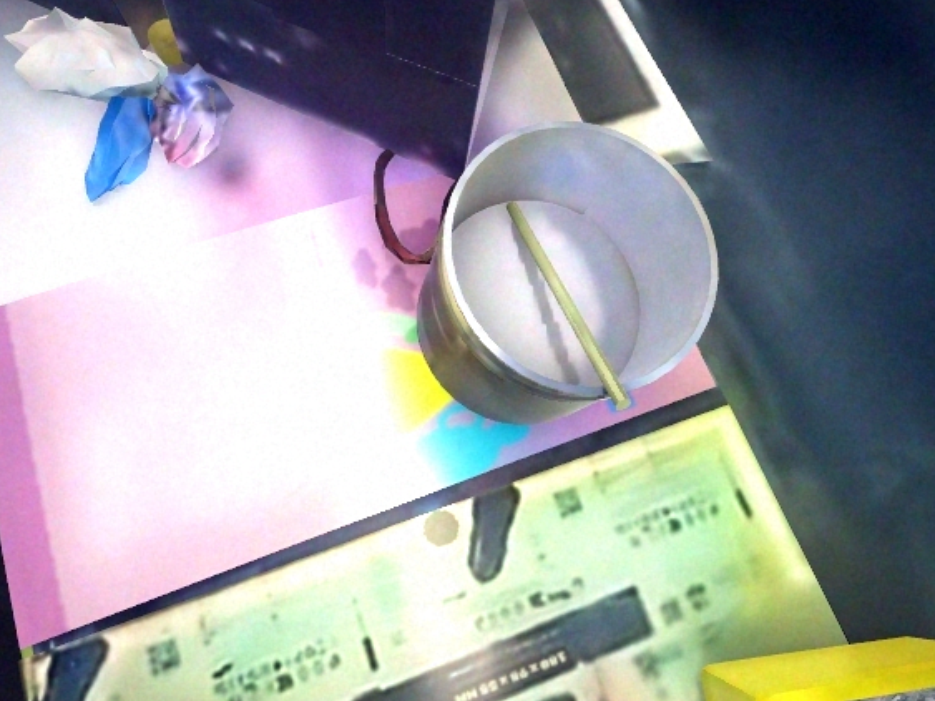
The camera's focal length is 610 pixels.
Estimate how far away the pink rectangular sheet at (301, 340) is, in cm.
36.0
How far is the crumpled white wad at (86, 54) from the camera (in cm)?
37.2
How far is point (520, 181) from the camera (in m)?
0.333
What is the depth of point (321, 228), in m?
0.368
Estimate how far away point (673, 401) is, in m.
0.352
